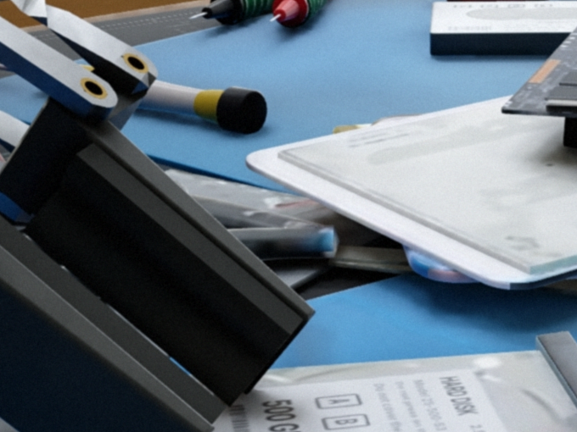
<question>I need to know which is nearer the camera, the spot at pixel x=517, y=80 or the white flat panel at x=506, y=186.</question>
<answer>white flat panel at x=506, y=186</answer>
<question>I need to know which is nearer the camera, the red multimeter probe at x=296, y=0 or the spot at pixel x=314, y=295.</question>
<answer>spot at pixel x=314, y=295</answer>
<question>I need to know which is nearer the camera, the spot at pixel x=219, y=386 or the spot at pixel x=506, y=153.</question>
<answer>spot at pixel x=219, y=386</answer>
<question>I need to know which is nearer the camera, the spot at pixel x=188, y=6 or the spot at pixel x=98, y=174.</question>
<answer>spot at pixel x=98, y=174</answer>
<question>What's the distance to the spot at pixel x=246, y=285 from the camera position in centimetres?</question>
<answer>32.0</answer>
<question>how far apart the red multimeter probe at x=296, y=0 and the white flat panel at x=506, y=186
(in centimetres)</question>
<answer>27.5</answer>
